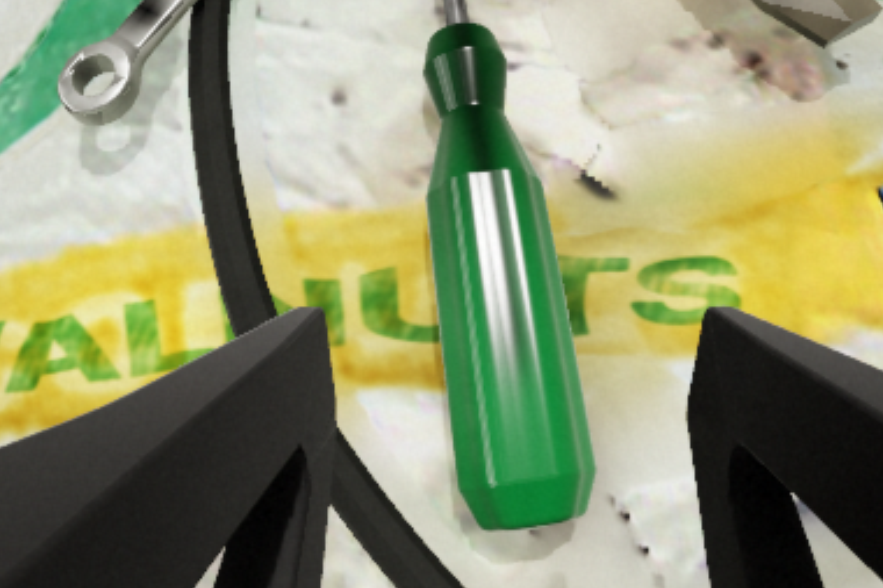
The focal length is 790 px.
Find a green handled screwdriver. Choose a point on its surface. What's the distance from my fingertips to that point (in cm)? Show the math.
Where the fingertips would meet: pixel (514, 362), depth ≈ 8.0 cm
Green handled screwdriver: pixel (505, 449), depth ≈ 12.9 cm
Ahead = object depth − fingertip depth = 12.9 − 8.0 = 4.9 cm
Right of the fingertips ≈ 0.1 cm
Down from the fingertips ≈ 2.1 cm
Straight-line distance = √(ahead² + right² + down²) = √(4.9² + 0.1² + 2.1²) = 5.3 cm
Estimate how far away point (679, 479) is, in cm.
15.0
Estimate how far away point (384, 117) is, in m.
0.17
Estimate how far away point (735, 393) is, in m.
0.07
